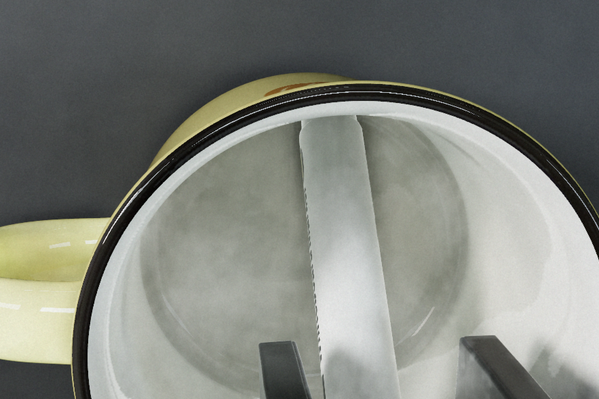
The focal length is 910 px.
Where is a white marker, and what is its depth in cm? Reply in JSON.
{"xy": [360, 289], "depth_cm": 18.3}
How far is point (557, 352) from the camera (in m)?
0.173
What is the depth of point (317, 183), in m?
0.199
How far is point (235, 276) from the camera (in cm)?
23.2
